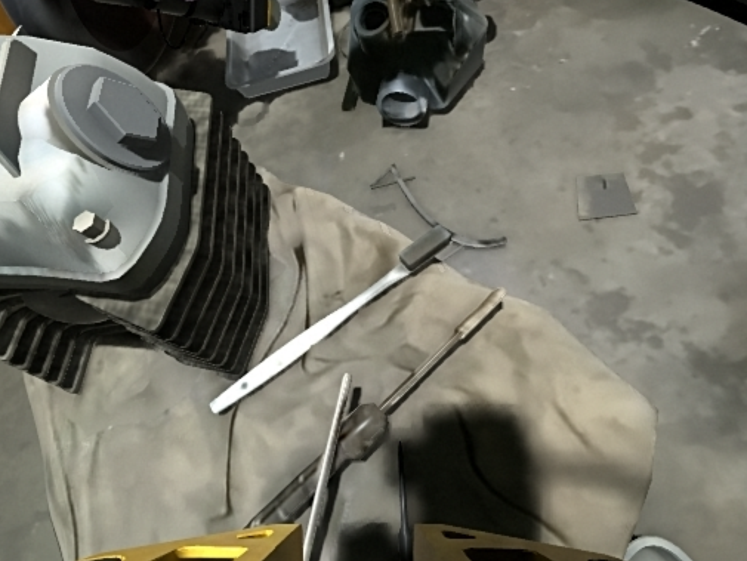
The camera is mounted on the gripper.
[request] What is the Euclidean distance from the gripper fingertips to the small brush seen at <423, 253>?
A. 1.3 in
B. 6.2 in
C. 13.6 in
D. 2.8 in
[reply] B
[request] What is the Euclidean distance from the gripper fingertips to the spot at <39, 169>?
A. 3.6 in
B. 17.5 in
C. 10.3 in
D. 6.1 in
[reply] D
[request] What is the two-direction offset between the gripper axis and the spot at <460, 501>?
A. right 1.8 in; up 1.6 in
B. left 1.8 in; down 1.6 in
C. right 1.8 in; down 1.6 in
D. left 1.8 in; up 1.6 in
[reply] C
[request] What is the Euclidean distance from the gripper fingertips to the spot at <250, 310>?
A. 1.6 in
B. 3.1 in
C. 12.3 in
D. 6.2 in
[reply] D
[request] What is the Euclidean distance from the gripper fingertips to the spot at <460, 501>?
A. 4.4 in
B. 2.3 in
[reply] A
